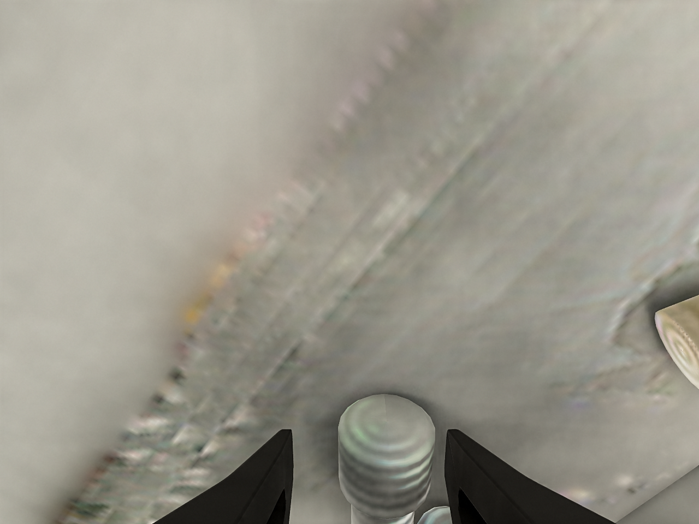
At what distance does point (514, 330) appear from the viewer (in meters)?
0.115

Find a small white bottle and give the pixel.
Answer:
(387, 476)

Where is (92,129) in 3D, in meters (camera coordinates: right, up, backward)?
(-0.054, 0.028, -0.096)

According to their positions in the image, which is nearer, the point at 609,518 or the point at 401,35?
the point at 401,35

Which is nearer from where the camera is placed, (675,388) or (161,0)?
(161,0)

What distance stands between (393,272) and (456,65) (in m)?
0.046

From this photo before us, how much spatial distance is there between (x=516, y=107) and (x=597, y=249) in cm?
3.9

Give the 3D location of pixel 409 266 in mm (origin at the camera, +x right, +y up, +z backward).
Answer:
(14, -1, -108)

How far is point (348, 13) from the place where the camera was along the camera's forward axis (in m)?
0.086

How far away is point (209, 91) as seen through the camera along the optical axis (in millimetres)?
92

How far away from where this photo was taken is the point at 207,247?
107 millimetres

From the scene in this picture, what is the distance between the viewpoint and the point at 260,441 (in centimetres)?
13.2

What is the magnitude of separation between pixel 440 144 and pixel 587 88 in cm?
3.0

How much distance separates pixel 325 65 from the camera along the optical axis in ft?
0.296

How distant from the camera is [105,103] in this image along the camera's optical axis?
0.094 metres

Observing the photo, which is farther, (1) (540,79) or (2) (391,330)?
(2) (391,330)

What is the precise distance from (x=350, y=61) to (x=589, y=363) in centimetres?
9.5

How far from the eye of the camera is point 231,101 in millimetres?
93
